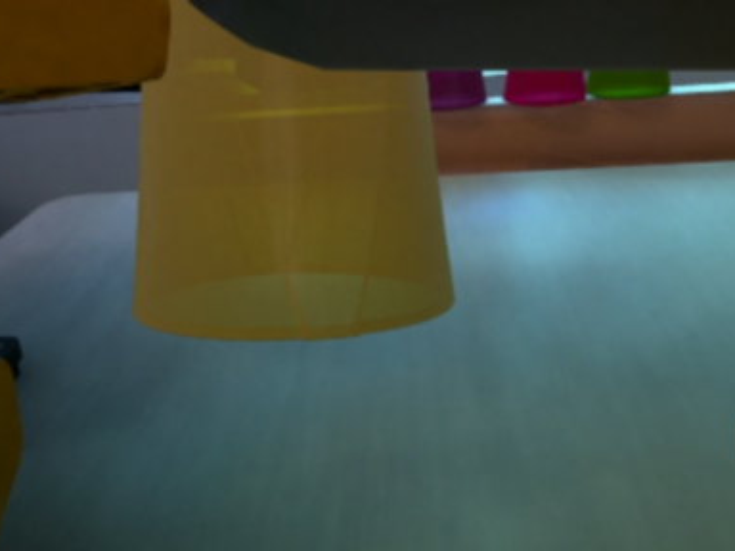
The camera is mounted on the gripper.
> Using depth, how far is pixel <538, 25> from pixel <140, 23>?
0.143m.
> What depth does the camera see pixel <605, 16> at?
0.021m.
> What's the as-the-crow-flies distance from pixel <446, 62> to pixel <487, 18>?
0.003m.
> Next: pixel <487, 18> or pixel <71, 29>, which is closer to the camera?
Pixel <487, 18>.
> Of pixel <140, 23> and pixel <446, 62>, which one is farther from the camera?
Pixel <140, 23>.
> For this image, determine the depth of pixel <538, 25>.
0.021m.
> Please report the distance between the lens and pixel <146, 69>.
0.154m.
